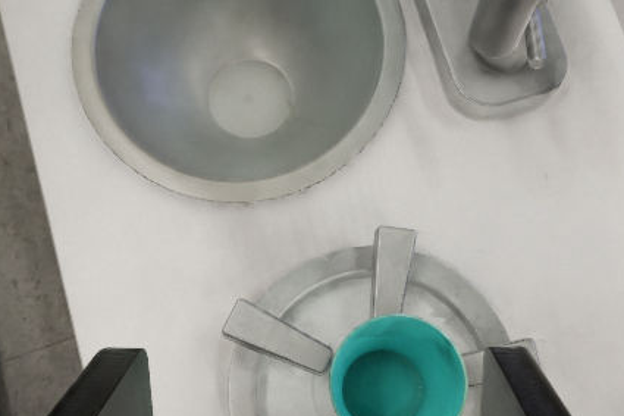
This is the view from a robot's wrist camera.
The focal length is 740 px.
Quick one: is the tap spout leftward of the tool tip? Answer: no
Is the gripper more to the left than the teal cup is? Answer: yes
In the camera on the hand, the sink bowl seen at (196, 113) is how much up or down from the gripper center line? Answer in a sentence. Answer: In the tool frame, the up-or-down offset from the tool line to the sink bowl is 13 mm up.
